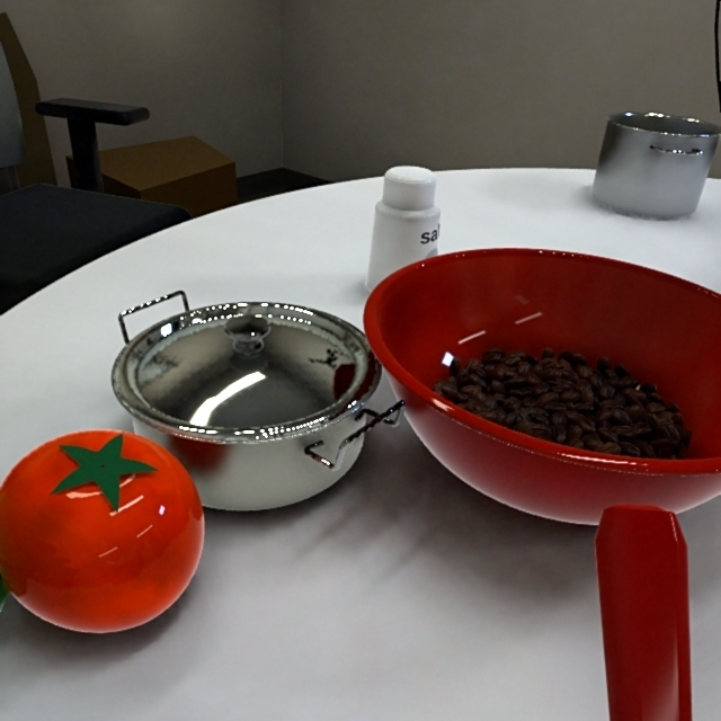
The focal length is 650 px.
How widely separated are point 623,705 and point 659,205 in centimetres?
52.2

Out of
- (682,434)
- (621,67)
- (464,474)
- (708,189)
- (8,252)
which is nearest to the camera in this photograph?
(464,474)

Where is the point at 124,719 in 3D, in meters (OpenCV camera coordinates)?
(-0.061, 0.093, 0.167)

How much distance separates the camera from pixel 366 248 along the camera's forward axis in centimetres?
45.6

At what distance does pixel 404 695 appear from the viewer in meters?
0.176

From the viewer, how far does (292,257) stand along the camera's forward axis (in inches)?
17.15

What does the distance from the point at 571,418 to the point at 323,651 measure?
133 millimetres

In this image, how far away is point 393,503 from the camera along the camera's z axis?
0.785 feet

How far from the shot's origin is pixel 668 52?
1826 millimetres

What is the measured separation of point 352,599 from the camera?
7.94 inches

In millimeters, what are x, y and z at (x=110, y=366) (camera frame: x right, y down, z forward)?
(-119, 3, 309)

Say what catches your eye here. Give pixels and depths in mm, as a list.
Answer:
- toy tomato (92, 535): 168 mm
- silver low pot (248, 483): 220 mm
- beans (475, 389): 274 mm
- red spoon (637, 681): 94 mm

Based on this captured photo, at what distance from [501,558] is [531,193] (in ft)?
1.464

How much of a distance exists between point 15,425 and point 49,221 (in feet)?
3.700

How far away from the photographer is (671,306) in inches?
11.32

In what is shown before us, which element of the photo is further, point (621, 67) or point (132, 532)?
point (621, 67)

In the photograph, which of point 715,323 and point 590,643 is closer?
point 590,643

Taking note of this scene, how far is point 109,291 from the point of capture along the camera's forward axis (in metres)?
0.379
